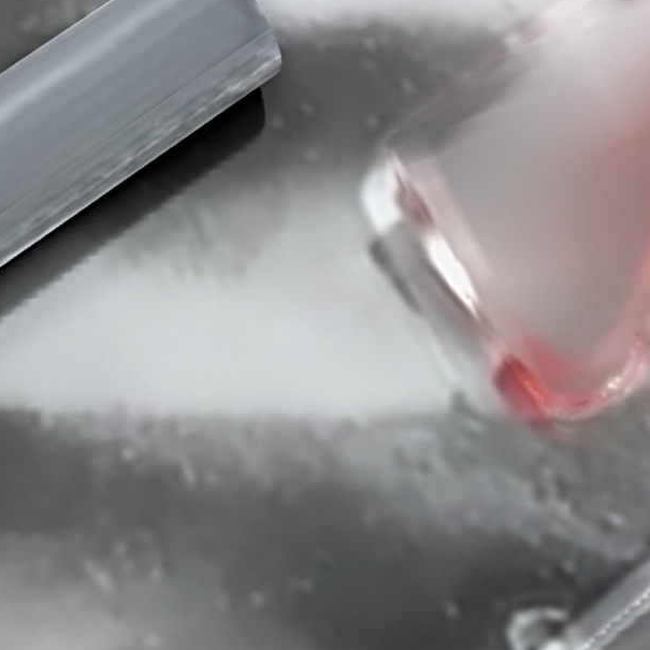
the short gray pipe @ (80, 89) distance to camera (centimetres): 26.0
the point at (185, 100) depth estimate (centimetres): 26.6
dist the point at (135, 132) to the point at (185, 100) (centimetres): 0.8
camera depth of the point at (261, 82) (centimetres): 27.5
